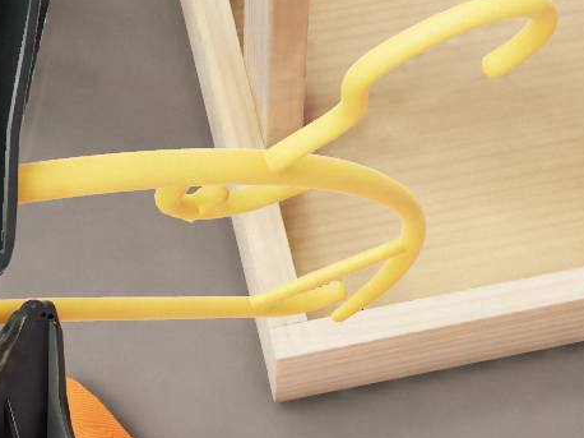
distance camera to point column 446, row 74 - 116.9 cm
estimated 3D distance, point column 33, row 418 to the empty yellow hanger near column 80, row 176 - 10.9 cm
the empty yellow hanger near column 80, row 176 camera range - 59.7 cm
depth to point column 180, row 312 - 76.3 cm
